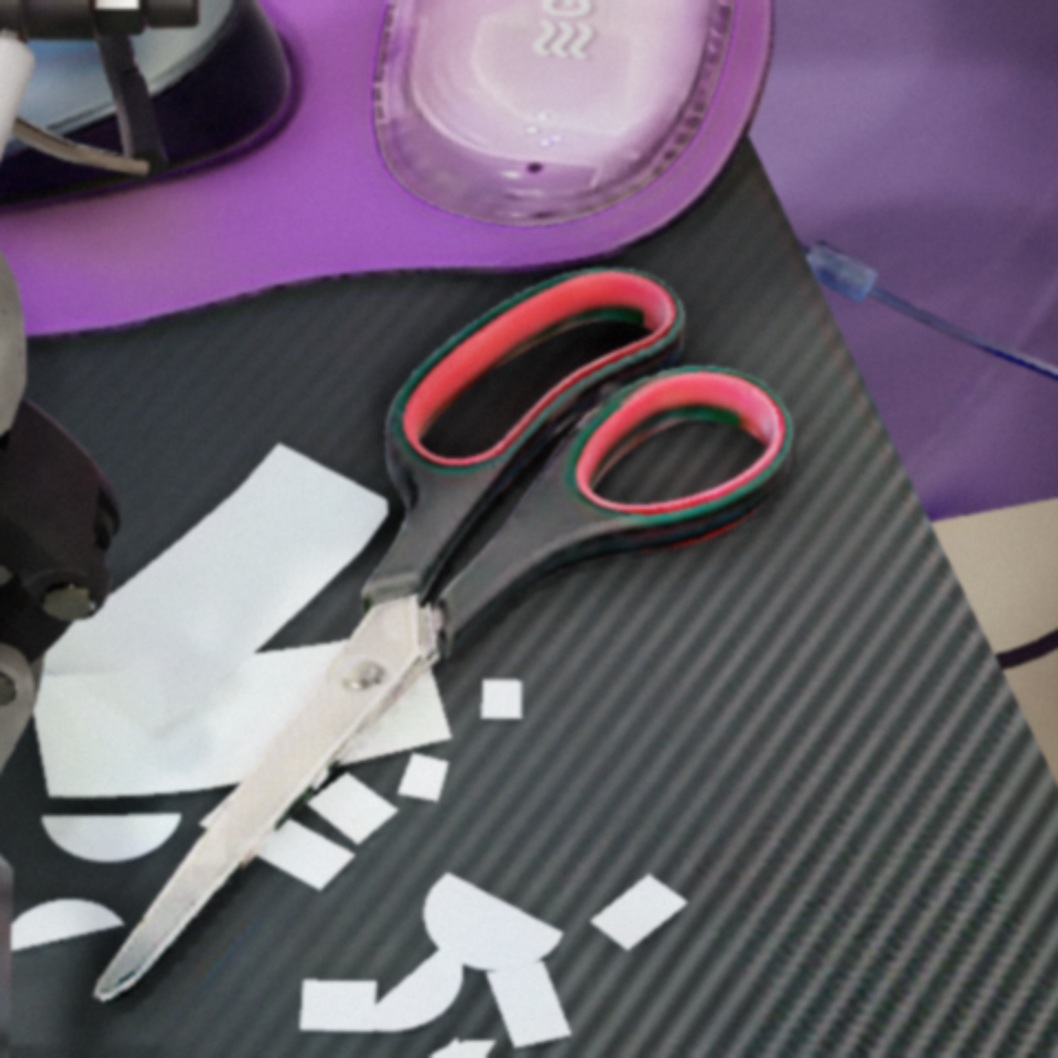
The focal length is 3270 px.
Query: Estimate how far the half circle scrap located at x=470, y=924 lies from the oblong scrap located at x=631, y=922 in the physical scene. In cm, please. Format: JSON
Result: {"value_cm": 2.6}
